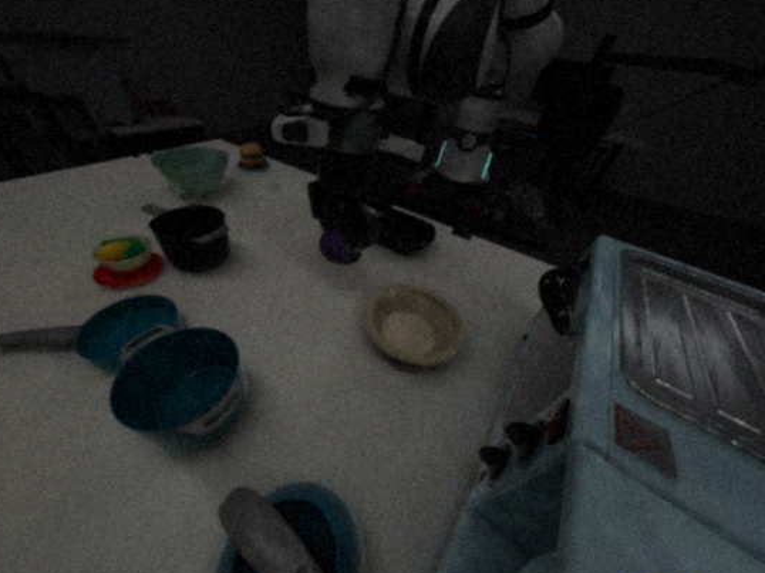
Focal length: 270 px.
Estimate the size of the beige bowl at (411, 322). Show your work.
Actual size ~ 15.7 cm
Edges: (366, 301), (460, 347)
Size in pixels = sqrt((460 - 366)**2 + (347 - 301)**2) = 105 px
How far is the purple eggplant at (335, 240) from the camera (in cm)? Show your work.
Actual size ~ 6.2 cm
Edges: (335, 223), (335, 262)
Size in pixels = 262 - 223 = 39 px
Distance = focal length * actual size / size in pixels = 270 * 6.2 / 39 = 42.9 cm
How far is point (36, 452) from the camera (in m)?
0.283
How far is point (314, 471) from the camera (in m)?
0.298
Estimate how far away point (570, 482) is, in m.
0.139
